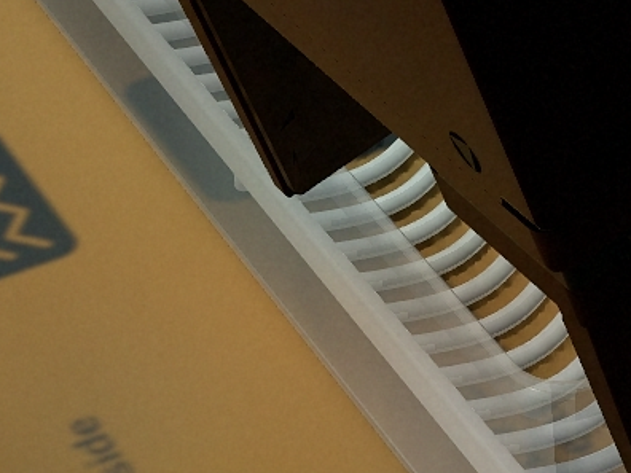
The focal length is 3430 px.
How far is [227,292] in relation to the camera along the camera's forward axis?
602mm

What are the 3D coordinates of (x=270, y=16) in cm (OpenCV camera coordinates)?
(-0.4, -2.2, 33.6)

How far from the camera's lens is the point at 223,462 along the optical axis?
1.858 feet

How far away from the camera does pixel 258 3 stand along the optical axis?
0.34 m

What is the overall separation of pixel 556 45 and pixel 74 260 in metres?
0.33

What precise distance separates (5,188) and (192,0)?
221mm

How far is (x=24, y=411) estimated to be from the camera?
579 millimetres

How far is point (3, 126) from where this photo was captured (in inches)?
25.40

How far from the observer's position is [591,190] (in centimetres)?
30.0

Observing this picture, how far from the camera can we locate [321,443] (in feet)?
1.87

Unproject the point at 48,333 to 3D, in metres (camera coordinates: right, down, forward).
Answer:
(-0.046, 0.017, 0.595)

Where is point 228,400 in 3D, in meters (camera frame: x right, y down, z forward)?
(-0.015, 0.028, 0.579)

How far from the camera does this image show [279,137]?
429mm

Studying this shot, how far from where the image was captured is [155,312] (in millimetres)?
599
